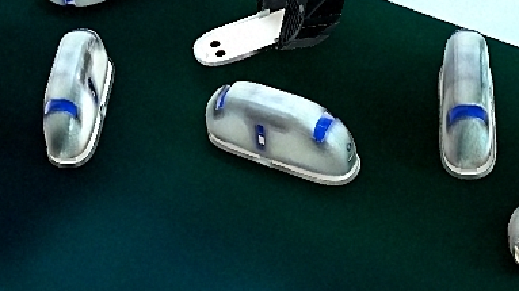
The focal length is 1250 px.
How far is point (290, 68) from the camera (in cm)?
80.4
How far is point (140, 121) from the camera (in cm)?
79.2
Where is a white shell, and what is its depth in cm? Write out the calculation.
Pixel: (468, 57)
Edge pixels: (441, 99), (490, 99)
Apparent size = 490 − 441 = 49 px
True size ≈ 2.8 cm
Distance = focal length × true size ÷ apparent size = 1250 × 2.8 ÷ 49 = 71.4 cm
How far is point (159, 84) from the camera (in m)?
0.81
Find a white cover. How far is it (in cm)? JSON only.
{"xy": [263, 29], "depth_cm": 80.5}
